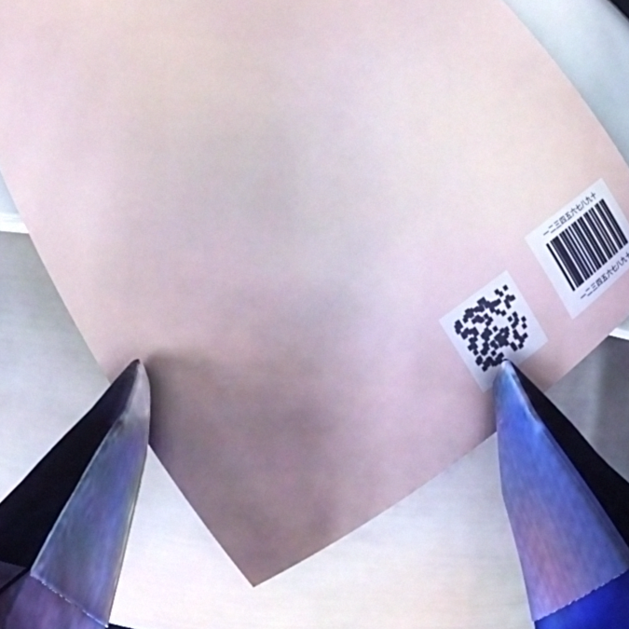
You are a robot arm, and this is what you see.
camera depth of the spot at pixel [401, 28]:
12 cm
measured distance the spot at pixel [577, 533] to the spot at pixel [522, 72]:
12 cm
the spot at pixel [544, 229] ↔ the spot at pixel [335, 414] distance:
7 cm
Euclidean distance the spot at pixel [39, 177] to the spot at pixel [217, 319]:
6 cm
